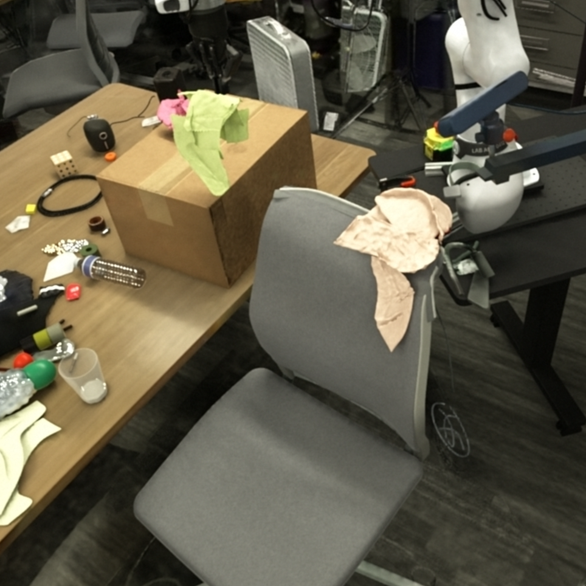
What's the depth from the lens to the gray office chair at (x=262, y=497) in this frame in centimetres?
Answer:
146 centimeters
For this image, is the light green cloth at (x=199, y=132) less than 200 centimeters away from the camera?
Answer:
yes
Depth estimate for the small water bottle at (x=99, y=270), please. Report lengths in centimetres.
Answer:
174 centimeters
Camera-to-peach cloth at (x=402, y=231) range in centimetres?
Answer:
122 centimeters
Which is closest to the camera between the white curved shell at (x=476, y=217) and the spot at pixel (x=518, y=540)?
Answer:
the white curved shell at (x=476, y=217)
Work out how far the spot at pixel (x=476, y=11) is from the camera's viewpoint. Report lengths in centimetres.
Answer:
135 centimeters
